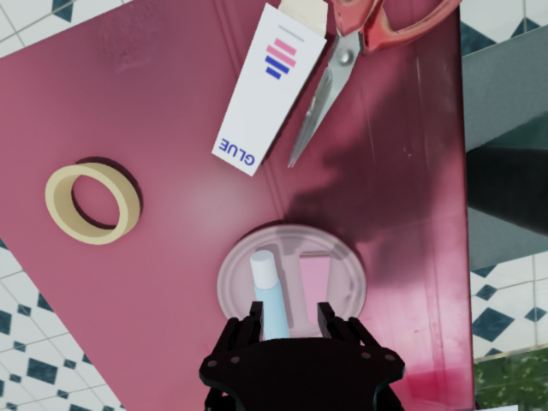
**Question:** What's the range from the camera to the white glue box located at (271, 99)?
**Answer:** approximately 157 mm

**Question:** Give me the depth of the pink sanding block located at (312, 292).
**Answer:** approximately 228 mm

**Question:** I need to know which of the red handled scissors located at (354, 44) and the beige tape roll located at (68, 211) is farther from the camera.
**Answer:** the beige tape roll

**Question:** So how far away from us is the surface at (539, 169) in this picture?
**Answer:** approximately 317 mm

